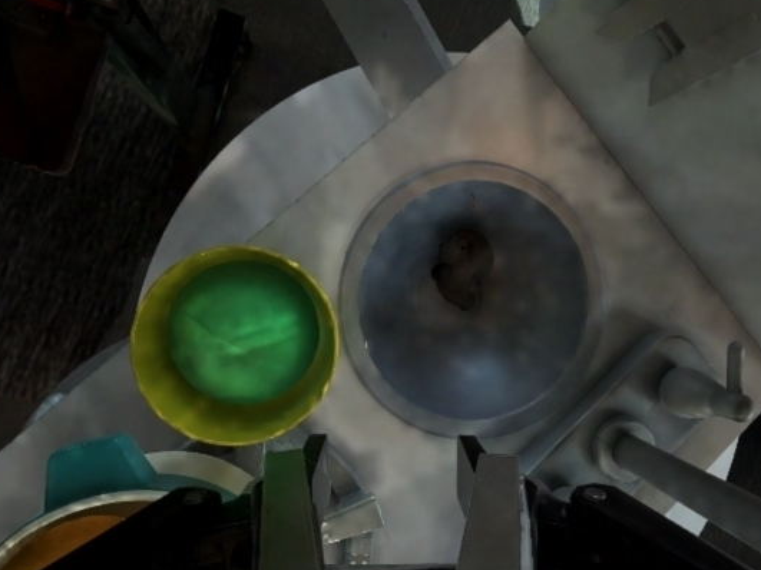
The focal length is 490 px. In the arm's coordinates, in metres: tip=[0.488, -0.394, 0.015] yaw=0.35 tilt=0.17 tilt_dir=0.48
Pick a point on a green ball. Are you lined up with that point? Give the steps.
Green ball: pixel (225, 327)
Spot straight below the gripper: (360, 389)
Gap right in the image ≈ -0.060 m
Gap up in the image ≈ 0.045 m
Image right, in the arm's axes = (cos(yaw), sin(yaw)) = (cos(0.35), sin(0.35)) = (0.939, 0.343)
Image up, in the arm's axes = (-sin(yaw), cos(yaw)) = (-0.343, 0.939)
Move = gap right × image right + gap up × image up = -0.060 × (0.939, 0.343) + 0.045 × (-0.343, 0.939) = (-0.072, 0.022) m
Target = tip + move = (0.488, -0.394) + (-0.072, 0.022) = (0.416, -0.372) m
Distance to move = √((-0.072)² + 0.022²) = 0.075 m
Lined up (within 0.02 m)? 0.075 ≥ 0.02, so no
